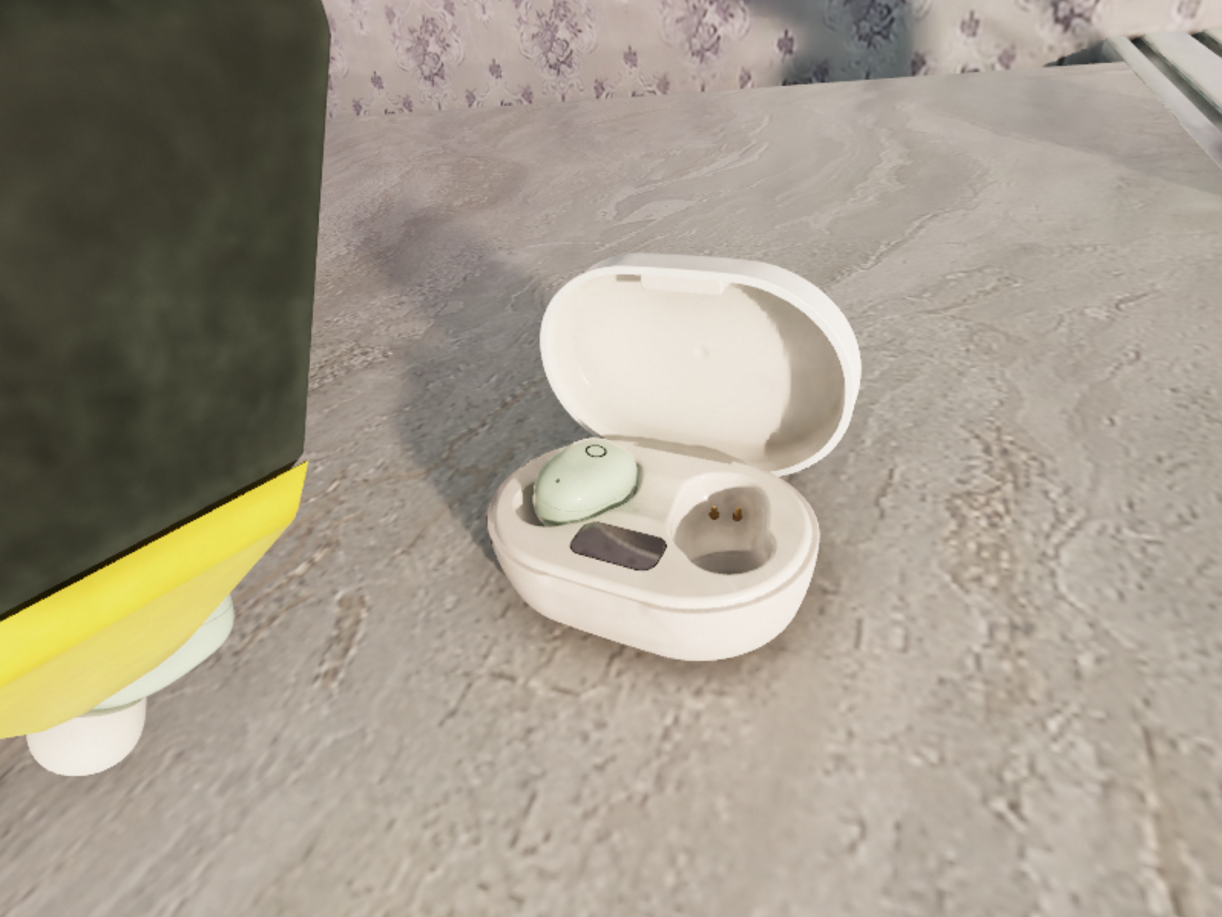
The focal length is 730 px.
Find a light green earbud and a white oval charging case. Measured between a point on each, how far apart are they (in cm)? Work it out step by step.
Light green earbud: at (571, 491), depth ≈ 12.8 cm
White oval charging case: at (707, 364), depth ≈ 14.0 cm
Difference in the image plane ≈ 3.6 cm
Depth difference = 14.0 - 12.8 = 1.2 cm
Total distance = √(difference in the image plane² + depth difference²) = √(3.6² + 1.2²) = 3.8 cm
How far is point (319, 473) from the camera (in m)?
0.186
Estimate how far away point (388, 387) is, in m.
0.217
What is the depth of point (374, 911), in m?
0.099
